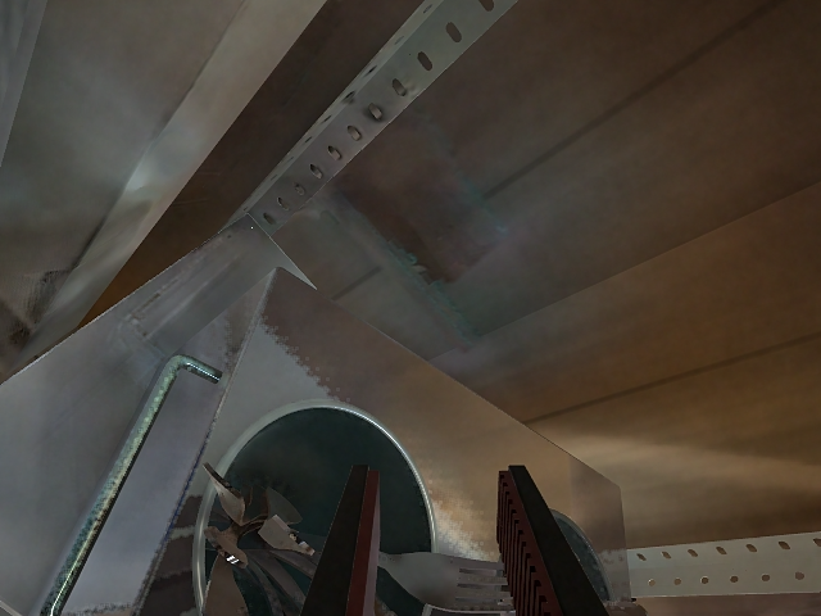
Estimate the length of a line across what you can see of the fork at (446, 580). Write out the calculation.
Real span ≈ 2.5 cm
Edges: (443, 610), (449, 555)
Span in the image = √((449 − 443)² + (610 − 555)²) = 55 px
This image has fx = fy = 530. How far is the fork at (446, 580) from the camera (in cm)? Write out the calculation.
Depth = focal length × real span ÷ span in the image = 530 × 2.5 ÷ 55 = 24.1 cm
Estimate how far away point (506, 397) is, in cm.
49.1
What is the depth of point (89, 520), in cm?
17.8
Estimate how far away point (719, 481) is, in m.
0.451
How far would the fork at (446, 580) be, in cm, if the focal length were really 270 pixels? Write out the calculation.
Depth = focal length × real span ÷ span in the image = 270 × 2.5 ÷ 55 = 12.3 cm
